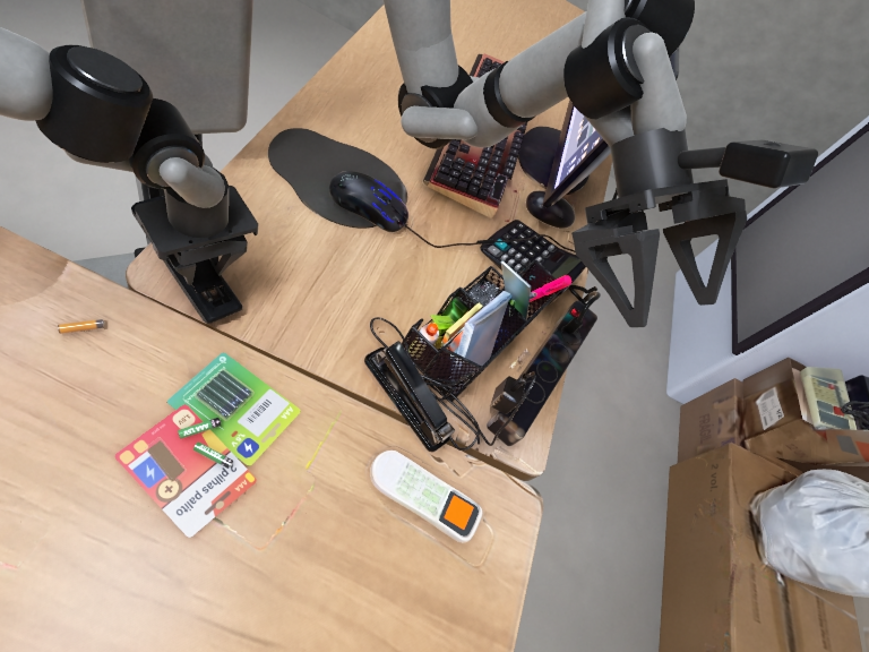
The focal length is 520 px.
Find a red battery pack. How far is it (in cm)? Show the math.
Position in the image: (161, 455)
Endpoints: (149, 429), (224, 510)
Size in the image = sqrt((224 - 149)**2 + (510 - 429)**2) = 110 px
True size ~ 12.1 cm
Distance from the camera = focal length * true size / size in the image = 520 * 12.1 / 110 = 57.2 cm
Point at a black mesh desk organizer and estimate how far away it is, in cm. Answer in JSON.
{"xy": [431, 360], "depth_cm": 69.4}
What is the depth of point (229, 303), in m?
0.657
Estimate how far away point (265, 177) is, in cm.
80.8
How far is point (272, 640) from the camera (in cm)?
51.9
